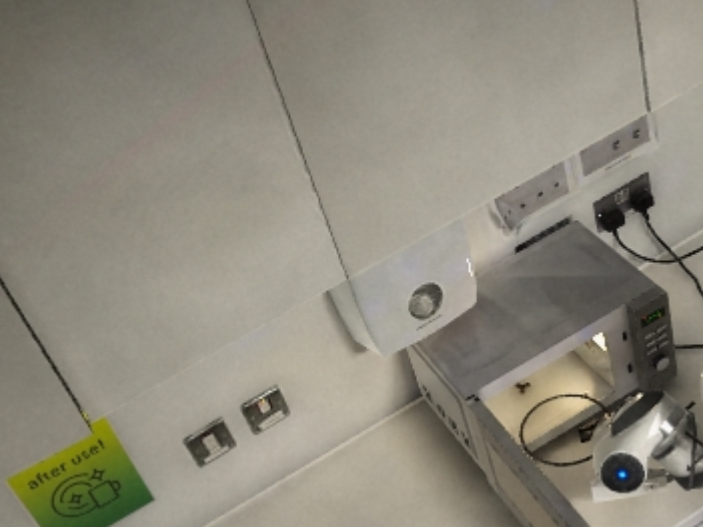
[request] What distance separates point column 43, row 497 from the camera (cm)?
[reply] 214 cm
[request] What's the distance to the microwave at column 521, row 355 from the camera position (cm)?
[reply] 214 cm
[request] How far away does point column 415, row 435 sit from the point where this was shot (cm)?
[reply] 240 cm
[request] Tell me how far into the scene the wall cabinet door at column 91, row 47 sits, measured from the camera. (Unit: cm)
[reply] 145 cm
